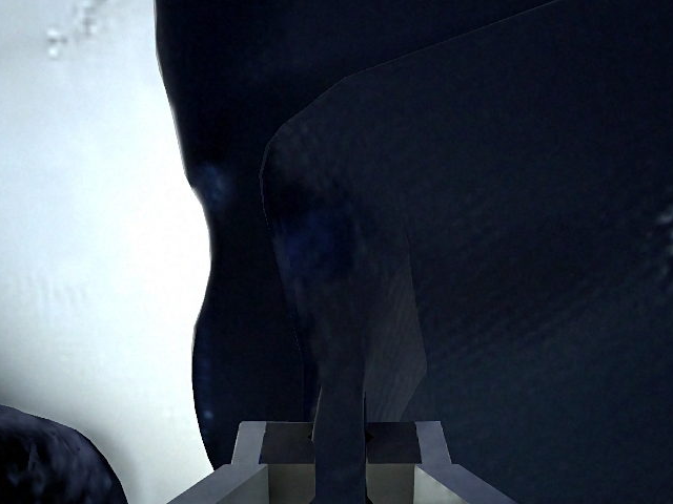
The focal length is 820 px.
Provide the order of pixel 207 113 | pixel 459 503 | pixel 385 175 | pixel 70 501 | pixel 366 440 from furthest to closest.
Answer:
1. pixel 70 501
2. pixel 207 113
3. pixel 385 175
4. pixel 366 440
5. pixel 459 503

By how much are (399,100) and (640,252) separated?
75 mm

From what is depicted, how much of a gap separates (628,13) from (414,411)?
103mm

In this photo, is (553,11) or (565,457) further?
(565,457)

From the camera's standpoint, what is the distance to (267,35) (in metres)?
0.196

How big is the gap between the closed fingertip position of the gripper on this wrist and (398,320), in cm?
3.1

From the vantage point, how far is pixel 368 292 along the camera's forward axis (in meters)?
0.161

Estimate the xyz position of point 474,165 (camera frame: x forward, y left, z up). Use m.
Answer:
(0.184, -0.031, 0.019)

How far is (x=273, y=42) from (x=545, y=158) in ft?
0.228

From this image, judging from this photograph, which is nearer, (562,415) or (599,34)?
(599,34)

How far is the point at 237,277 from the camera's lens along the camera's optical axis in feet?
0.700

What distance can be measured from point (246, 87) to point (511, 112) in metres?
0.064

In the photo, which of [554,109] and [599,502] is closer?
[554,109]

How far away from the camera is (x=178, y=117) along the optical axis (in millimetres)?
213

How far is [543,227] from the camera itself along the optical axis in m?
0.192

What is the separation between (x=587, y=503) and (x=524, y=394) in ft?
0.136

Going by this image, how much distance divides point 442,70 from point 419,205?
29mm

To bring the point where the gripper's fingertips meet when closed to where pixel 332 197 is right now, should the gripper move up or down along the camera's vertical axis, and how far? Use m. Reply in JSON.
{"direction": "up", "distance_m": 0.050}

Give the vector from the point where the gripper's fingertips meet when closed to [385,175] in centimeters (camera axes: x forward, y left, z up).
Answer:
(1.6, -1.0, 5.5)

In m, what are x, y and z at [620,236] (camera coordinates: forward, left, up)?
(0.199, -0.069, 0.004)

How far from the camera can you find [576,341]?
203 mm

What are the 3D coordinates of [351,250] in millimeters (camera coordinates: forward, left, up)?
(160, -3, 0)

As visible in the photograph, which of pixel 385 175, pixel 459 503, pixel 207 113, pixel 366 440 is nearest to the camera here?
pixel 459 503

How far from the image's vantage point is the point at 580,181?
0.191 m

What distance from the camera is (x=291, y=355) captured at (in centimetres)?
22.0

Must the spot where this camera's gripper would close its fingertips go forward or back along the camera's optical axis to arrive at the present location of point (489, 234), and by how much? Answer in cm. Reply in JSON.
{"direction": "forward", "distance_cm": 2.8}

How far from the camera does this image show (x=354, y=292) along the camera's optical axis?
6.21 inches
